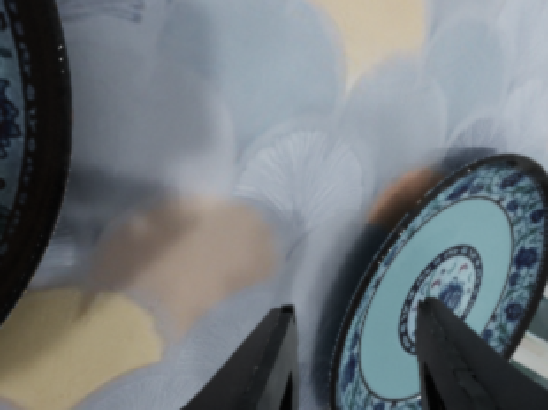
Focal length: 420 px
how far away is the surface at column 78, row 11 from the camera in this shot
Estimated at 10.8 cm.
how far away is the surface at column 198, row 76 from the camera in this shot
Estimated at 12.6 cm.
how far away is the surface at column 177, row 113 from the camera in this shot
Estimated at 12.7 cm.
